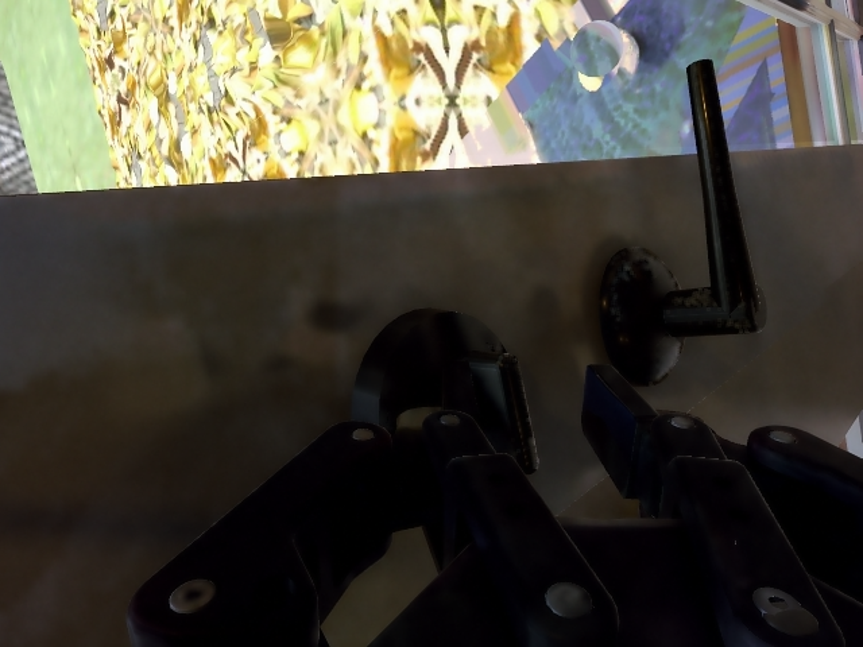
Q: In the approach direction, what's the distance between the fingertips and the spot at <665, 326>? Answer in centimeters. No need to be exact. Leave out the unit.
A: 9
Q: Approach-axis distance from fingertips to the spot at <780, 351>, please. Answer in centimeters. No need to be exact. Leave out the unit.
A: 24
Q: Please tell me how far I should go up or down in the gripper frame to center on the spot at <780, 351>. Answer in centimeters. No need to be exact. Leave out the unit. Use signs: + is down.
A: 8
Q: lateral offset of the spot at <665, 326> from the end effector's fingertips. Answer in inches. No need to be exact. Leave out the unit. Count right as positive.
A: 3
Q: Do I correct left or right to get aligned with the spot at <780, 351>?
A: right
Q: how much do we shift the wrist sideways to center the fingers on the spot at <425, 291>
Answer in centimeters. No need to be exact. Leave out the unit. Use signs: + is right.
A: -3
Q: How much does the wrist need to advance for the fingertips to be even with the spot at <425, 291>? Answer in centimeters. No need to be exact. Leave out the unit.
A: 3
